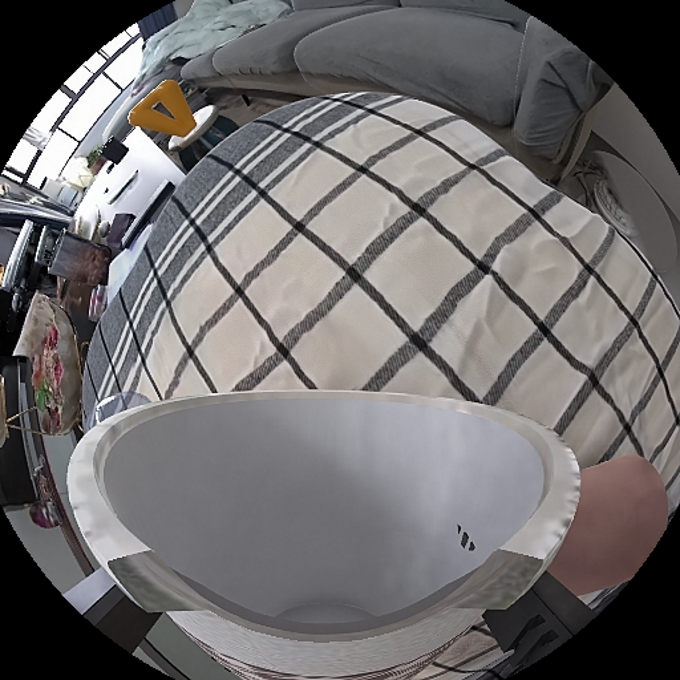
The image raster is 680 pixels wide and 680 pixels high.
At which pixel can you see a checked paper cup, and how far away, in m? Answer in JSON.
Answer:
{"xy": [348, 546], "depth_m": 0.066}

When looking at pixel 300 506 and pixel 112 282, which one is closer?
pixel 300 506

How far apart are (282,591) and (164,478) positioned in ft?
0.214

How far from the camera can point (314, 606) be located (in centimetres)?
6.0

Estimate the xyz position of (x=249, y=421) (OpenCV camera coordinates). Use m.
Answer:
(-0.024, 0.022, 0.065)

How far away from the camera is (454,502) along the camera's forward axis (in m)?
0.048

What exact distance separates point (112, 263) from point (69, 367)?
23.7 cm

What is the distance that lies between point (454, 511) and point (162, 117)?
1.174 metres

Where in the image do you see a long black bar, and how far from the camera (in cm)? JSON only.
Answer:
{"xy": [142, 222], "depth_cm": 35.2}

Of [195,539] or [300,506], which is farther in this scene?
[300,506]

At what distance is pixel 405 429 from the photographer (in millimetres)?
65

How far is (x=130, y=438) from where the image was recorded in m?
0.030

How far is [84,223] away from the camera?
484 mm

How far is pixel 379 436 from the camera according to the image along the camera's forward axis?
69 millimetres

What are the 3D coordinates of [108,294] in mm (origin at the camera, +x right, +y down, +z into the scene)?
(-467, -92, 371)

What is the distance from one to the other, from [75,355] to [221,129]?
0.991 meters

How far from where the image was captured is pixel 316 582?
6.4 cm

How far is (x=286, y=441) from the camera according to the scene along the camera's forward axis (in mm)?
69

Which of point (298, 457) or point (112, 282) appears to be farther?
point (112, 282)
